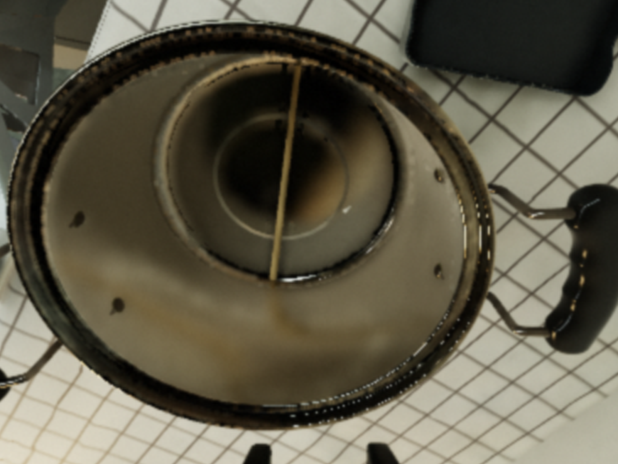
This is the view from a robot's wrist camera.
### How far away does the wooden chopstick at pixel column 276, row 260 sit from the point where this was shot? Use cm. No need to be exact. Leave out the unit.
31

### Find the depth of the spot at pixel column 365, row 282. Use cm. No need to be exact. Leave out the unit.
29

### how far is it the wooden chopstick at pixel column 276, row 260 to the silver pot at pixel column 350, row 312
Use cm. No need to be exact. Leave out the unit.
8

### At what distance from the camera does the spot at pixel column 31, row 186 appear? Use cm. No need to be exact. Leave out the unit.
15

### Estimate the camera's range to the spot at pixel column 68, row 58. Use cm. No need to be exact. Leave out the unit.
50

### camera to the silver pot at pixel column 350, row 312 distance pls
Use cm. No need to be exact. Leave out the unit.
27

